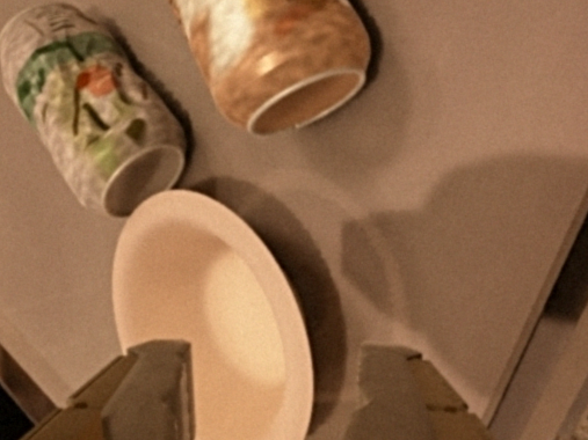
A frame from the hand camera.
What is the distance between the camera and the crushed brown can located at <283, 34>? 22.7 cm
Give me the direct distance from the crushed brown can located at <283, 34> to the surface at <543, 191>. 10.6 cm
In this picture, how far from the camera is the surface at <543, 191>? 23.0 cm
